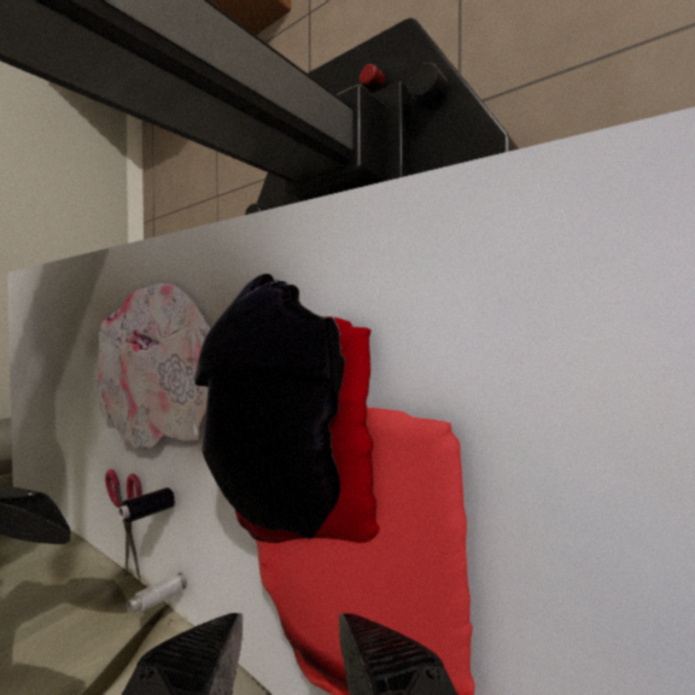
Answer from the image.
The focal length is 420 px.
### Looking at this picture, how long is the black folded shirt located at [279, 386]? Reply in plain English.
Along its longest axis, the black folded shirt located at [279, 386] measures 188 mm.

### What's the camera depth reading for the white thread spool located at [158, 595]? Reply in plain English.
The depth at the white thread spool located at [158, 595] is 436 mm.

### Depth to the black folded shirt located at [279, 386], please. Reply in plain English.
Looking through the camera, the black folded shirt located at [279, 386] is about 282 mm away.

